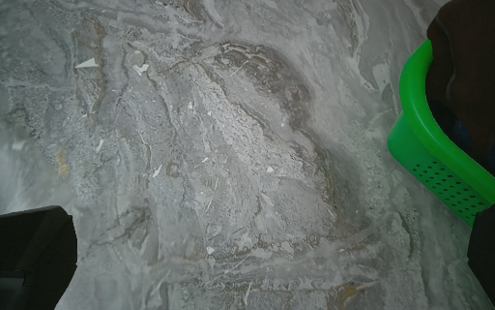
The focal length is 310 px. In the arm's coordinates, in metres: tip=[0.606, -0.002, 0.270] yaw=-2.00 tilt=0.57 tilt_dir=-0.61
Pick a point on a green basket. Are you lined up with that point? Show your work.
Green basket: pixel (432, 145)
Going straight down, the gripper lands at: (227, 248)
Gap right in the picture ≈ 0.123 m
Gap up in the picture ≈ 0.061 m
Picture right, in the arm's axes = (cos(yaw), sin(yaw)) = (cos(-2.00), sin(-2.00)) = (-0.416, -0.909)
Picture up, in the arm's axes = (-sin(yaw), cos(yaw)) = (0.909, -0.416)
Move = gap right × picture right + gap up × picture up = 0.123 × (-0.416, -0.909) + 0.061 × (0.909, -0.416) = (0.004, -0.137) m
Goal = tip + move = (0.606, -0.002) + (0.004, -0.137) = (0.610, -0.139) m
Distance to move = √(0.004² + (-0.137)²) = 0.137 m
Lined up (within 0.02 m)? 0.137 ≥ 0.02, so no
